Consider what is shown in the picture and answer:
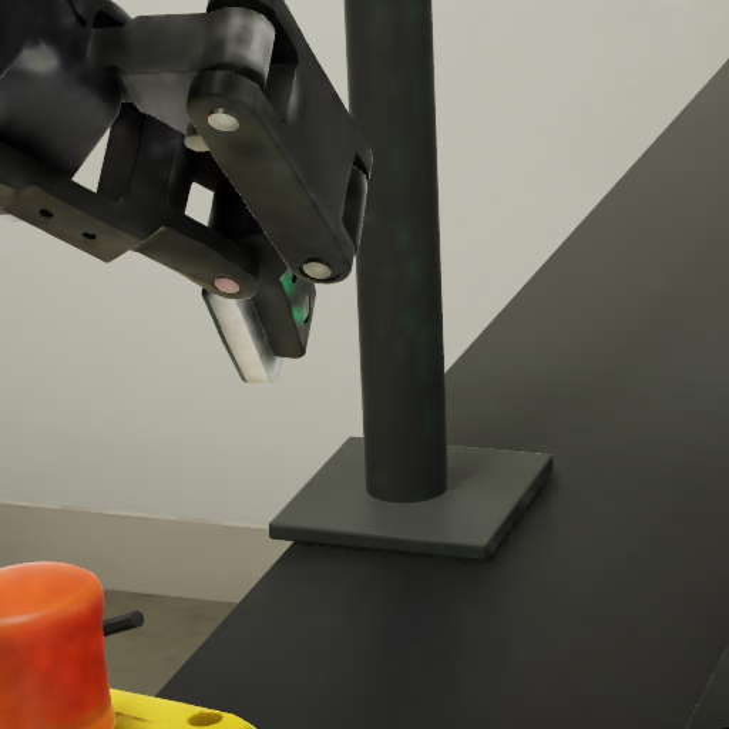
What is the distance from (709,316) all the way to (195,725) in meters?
0.483

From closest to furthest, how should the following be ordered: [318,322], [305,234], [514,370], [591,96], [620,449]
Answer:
[305,234] → [620,449] → [514,370] → [591,96] → [318,322]

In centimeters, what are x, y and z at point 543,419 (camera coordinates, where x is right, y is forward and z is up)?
(6.5, 101.6, -2.0)

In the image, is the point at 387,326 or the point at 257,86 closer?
the point at 257,86

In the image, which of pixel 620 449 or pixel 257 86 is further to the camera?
pixel 620 449

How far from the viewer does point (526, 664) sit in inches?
32.71

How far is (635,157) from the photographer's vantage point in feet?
7.850

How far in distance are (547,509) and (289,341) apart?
42.3 centimetres

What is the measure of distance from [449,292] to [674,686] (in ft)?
5.529

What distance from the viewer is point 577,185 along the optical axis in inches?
95.19

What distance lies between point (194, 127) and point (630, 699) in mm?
386

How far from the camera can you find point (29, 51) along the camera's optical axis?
1.464 feet

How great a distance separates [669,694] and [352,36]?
231 mm

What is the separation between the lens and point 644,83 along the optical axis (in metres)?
2.367

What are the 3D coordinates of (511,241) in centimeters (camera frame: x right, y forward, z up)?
(12.9, 245.5, 10.8)

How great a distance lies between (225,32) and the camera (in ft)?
1.483

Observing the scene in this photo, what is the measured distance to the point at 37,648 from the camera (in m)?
0.637

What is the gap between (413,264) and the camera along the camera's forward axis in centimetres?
90.5

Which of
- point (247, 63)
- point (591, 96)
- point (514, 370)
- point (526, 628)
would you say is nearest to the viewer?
point (247, 63)

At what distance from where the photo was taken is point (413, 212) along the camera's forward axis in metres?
0.899

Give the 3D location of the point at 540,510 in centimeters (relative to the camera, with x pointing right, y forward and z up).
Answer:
(5.9, 93.8, -4.9)

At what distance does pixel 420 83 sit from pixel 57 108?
435mm

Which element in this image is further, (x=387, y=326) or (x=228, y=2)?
(x=387, y=326)
